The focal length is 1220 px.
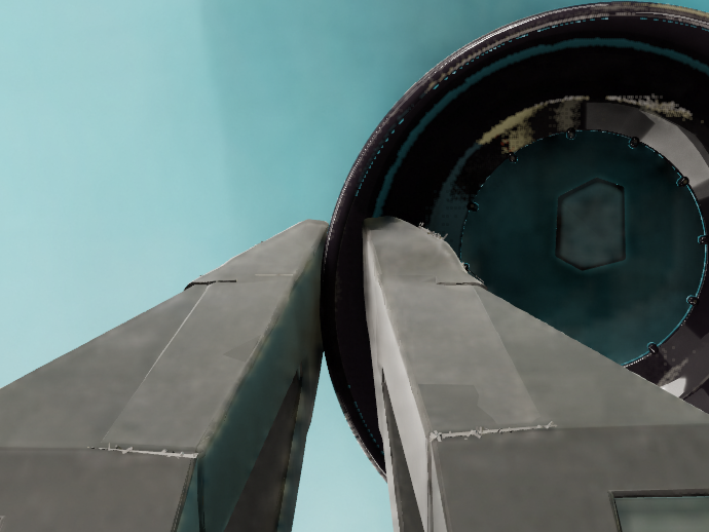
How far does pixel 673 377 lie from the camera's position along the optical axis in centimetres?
19.3

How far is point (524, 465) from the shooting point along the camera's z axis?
0.088m

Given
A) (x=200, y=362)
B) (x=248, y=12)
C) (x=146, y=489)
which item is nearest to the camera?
(x=146, y=489)

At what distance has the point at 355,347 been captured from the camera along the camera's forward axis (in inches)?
6.56

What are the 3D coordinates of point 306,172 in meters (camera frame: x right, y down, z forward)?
(-0.009, -0.017, 0.220)

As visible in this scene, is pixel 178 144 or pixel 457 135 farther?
pixel 178 144

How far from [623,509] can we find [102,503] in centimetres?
3.7

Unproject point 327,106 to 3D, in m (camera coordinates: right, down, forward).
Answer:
(-0.005, -0.028, 0.218)

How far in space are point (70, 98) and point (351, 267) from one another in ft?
0.253

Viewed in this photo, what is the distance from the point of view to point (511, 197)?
0.218 metres

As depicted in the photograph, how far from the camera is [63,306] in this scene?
0.228 m

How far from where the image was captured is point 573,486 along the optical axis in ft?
0.284

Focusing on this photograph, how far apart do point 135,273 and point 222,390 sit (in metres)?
0.127

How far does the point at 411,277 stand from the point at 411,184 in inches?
2.11

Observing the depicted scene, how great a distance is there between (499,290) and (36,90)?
90 mm

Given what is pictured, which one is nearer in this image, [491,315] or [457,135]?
[491,315]

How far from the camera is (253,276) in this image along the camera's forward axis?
0.134m

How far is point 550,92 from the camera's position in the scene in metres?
0.187

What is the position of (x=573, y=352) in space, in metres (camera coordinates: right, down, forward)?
(0.020, 0.008, 0.110)

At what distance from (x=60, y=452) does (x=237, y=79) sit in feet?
0.448

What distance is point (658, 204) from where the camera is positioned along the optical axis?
0.708ft

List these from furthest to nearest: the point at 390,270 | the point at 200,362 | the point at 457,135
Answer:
the point at 457,135
the point at 390,270
the point at 200,362

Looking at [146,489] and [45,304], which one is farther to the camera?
[45,304]
